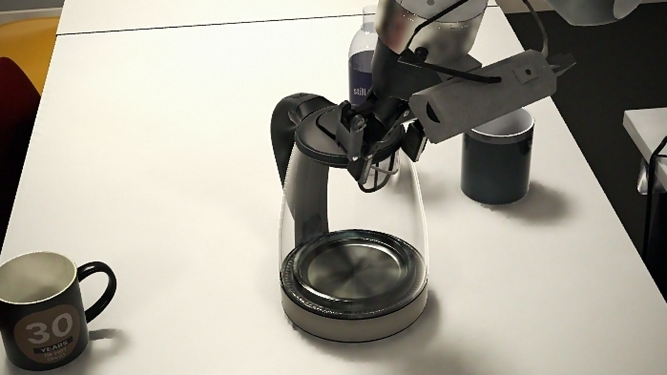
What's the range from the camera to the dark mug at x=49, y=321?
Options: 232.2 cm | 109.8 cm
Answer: 109.8 cm
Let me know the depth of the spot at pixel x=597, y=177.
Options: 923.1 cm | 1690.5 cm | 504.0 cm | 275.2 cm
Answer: 275.2 cm
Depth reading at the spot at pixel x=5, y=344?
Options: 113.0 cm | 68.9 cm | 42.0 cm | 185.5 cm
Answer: 113.0 cm
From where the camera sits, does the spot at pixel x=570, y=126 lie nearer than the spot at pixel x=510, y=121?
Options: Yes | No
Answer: No
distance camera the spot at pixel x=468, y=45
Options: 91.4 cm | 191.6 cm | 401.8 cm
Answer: 91.4 cm
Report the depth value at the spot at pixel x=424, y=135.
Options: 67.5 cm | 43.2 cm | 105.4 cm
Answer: 105.4 cm
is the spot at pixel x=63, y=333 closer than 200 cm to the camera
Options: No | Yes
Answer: Yes
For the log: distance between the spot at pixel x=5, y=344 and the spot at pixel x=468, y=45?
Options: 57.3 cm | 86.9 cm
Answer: 57.3 cm
